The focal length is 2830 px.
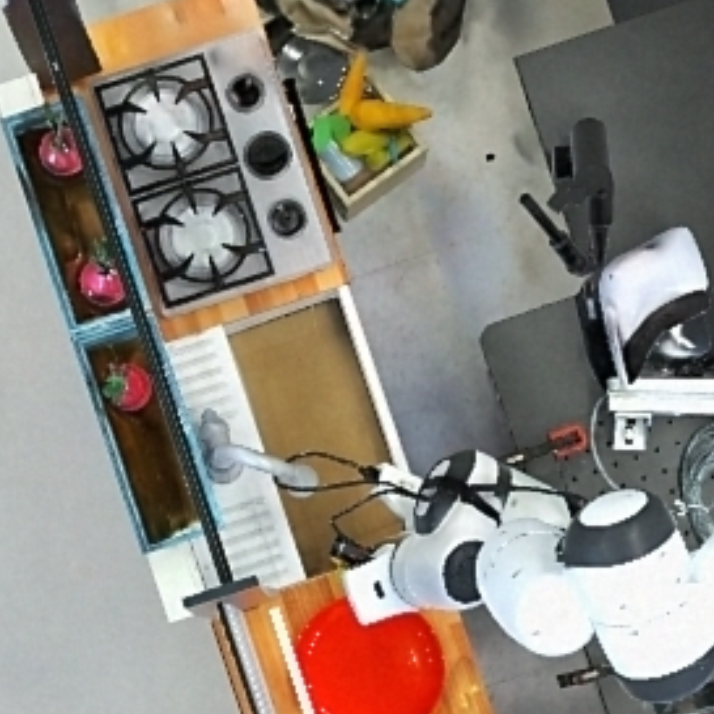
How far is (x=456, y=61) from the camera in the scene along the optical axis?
4.033 metres

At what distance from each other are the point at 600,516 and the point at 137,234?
2.962 ft

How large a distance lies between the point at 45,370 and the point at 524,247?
2.283 ft

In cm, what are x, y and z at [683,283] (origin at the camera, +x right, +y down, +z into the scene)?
(36.6, -8.2, 318.9)

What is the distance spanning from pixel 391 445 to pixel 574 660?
0.675 meters

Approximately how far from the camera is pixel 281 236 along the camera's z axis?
3417 mm

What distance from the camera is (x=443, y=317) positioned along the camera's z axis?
13.120 ft

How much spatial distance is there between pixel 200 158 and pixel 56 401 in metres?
0.669

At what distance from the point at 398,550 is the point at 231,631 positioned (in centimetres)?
29.4

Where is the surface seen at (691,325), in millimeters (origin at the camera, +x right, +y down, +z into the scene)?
(380, -35, 3232)

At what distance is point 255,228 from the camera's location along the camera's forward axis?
3.416 meters

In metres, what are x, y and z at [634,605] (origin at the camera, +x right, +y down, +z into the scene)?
(0.267, 0.239, 2.728)

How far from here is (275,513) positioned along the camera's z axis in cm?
339.9

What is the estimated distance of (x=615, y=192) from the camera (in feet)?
10.879

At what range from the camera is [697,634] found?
9.016ft

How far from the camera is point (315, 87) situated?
401.9 cm

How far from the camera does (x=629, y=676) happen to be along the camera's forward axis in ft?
9.107
